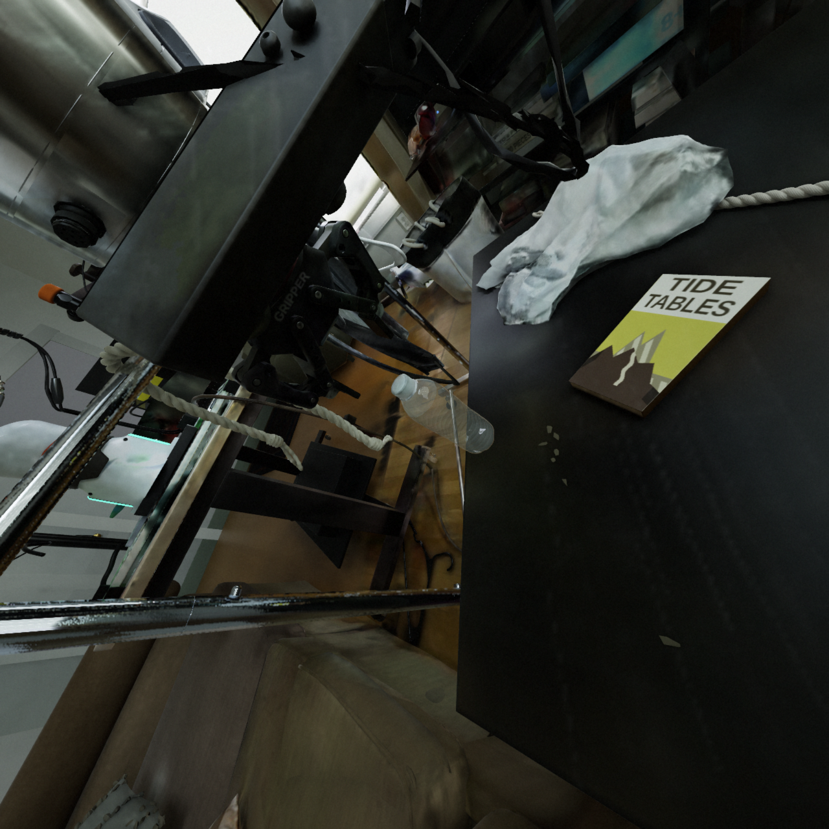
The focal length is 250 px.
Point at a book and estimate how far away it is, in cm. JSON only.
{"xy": [673, 328], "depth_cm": 28.8}
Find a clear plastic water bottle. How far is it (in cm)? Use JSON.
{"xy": [440, 408], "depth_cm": 32.2}
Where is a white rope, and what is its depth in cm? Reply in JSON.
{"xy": [180, 405], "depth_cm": 28.1}
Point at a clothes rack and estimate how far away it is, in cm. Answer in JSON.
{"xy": [32, 632], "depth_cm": 14.8}
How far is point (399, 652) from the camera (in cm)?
75.2
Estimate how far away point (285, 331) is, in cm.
17.7
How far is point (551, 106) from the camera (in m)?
0.990
